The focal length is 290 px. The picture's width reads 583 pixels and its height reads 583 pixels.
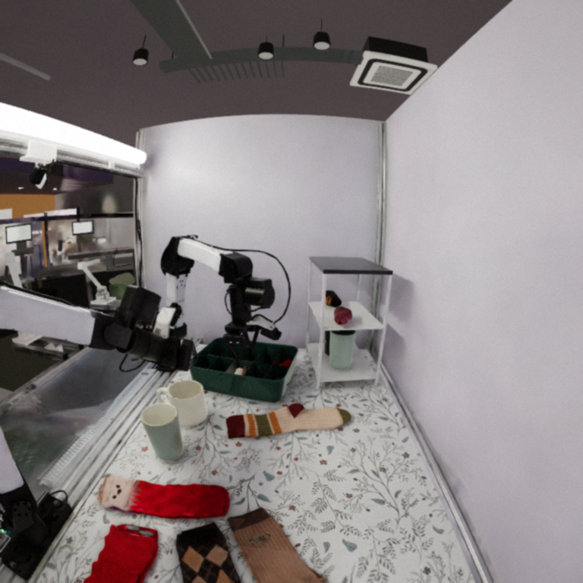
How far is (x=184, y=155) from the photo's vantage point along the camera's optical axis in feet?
3.44

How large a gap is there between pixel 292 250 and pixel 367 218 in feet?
1.05

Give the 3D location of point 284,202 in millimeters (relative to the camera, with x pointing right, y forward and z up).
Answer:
(-28, 1085, 345)

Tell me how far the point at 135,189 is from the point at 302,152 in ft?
2.35

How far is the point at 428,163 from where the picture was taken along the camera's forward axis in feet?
2.17

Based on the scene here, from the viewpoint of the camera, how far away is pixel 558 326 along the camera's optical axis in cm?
26.5

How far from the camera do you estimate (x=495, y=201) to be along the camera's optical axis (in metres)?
0.41

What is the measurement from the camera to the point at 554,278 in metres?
0.28

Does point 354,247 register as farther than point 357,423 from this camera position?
Yes

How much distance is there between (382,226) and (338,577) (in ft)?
3.55

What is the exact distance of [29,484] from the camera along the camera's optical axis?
1.089ft

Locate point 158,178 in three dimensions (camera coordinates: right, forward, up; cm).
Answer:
(-56.4, 107.2, 48.1)

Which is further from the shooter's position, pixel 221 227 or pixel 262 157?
pixel 221 227

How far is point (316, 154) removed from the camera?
3.397 feet

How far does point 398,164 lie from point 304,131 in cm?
38.8

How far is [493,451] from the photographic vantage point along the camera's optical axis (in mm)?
360
